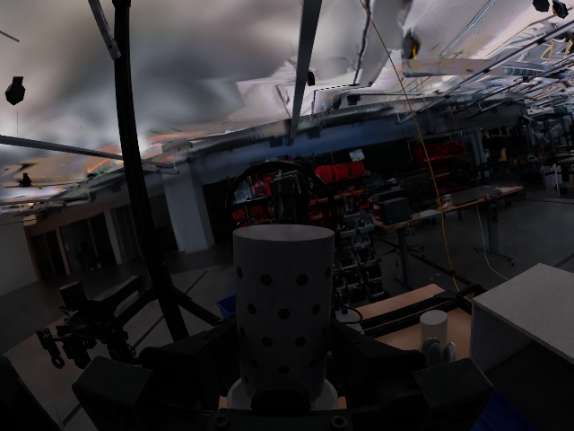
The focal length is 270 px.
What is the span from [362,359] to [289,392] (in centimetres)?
4.1

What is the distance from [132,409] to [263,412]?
51mm

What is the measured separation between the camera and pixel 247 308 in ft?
0.458

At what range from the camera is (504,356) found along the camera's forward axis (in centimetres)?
31.1

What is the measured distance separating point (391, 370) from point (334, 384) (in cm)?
12.8

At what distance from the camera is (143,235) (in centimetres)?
57.6

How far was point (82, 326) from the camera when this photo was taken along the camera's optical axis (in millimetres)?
461

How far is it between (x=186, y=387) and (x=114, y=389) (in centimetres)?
3.2

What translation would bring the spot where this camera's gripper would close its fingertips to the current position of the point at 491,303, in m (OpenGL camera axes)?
(0.264, -0.040, -0.096)

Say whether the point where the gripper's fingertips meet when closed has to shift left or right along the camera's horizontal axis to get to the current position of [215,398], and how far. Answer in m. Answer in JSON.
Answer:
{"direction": "left", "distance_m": 0.035}

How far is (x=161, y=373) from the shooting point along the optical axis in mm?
104

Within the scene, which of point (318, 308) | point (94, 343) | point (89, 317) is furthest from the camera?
point (89, 317)

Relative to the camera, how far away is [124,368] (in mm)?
91

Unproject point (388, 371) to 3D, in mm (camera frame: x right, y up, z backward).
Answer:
(45, -69, -102)

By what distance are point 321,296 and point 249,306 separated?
0.125 ft

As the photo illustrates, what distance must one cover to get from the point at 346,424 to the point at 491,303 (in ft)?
1.051

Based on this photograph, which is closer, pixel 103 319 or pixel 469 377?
pixel 469 377

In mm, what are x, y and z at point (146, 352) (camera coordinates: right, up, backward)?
(-62, -61, -101)

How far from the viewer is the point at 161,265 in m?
0.576

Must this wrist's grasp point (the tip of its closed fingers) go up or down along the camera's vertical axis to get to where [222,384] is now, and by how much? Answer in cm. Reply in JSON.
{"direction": "down", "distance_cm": 2.2}

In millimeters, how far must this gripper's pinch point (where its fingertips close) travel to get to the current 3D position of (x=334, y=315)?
491

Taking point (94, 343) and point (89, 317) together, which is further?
point (89, 317)

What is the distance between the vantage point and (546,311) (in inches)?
7.96

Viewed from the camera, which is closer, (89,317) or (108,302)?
(89,317)

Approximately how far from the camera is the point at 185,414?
0.305 ft

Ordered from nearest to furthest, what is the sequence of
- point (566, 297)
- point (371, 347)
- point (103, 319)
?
1. point (371, 347)
2. point (566, 297)
3. point (103, 319)

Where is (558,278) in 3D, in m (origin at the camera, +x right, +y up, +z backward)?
(0.378, -0.088, -0.242)
